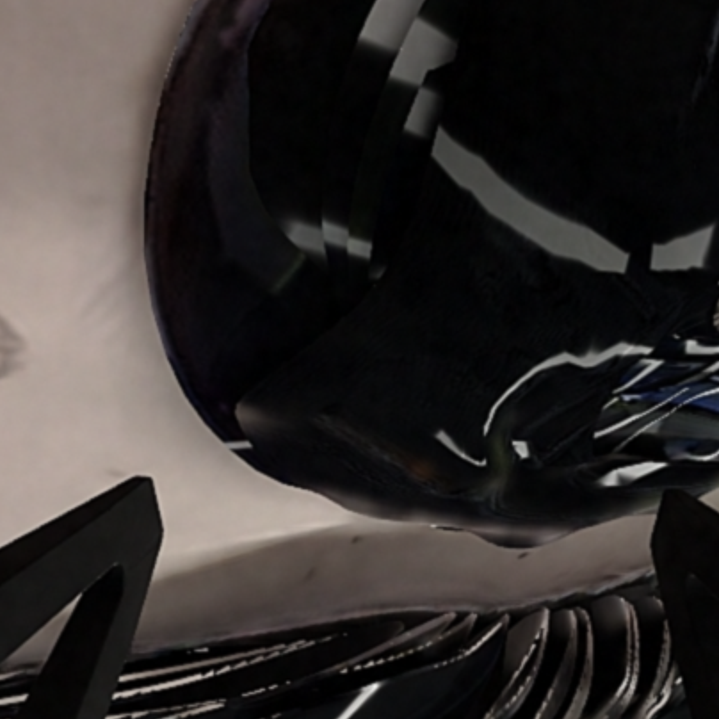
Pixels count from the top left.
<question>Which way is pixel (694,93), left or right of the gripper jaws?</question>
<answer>right</answer>
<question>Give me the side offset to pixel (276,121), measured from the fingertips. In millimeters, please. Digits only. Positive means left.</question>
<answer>25</answer>
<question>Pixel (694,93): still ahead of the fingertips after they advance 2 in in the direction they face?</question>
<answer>no</answer>
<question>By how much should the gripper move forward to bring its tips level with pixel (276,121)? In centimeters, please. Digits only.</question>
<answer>4.0</answer>
